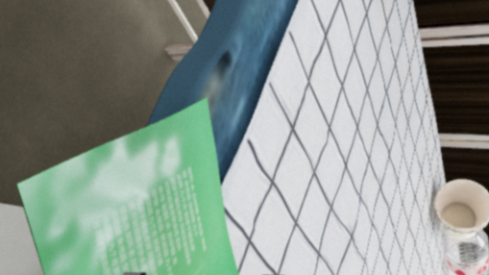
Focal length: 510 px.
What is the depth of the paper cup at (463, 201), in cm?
70.0
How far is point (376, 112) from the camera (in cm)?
44.5
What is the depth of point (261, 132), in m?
0.266
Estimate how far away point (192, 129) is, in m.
0.211
